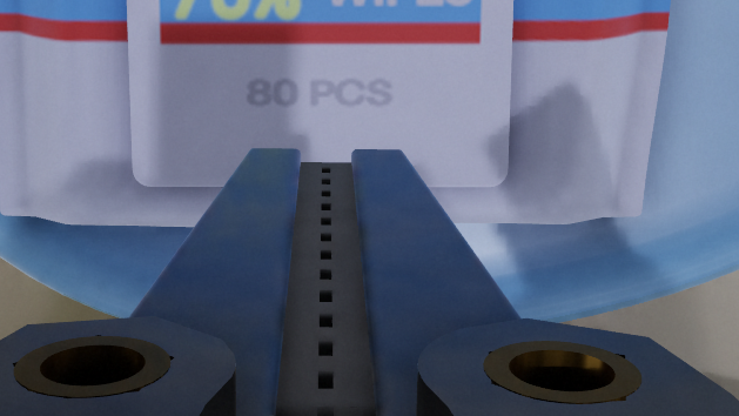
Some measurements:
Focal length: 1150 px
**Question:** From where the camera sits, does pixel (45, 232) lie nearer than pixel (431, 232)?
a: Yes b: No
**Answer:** b: No

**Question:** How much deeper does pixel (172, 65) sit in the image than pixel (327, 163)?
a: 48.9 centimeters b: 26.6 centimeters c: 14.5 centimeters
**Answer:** c: 14.5 centimeters

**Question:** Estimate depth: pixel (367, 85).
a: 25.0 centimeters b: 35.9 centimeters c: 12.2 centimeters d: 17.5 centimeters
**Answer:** a: 25.0 centimeters

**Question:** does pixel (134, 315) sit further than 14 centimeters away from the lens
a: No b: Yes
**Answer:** a: No

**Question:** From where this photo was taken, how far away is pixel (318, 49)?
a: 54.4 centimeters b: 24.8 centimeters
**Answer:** b: 24.8 centimeters

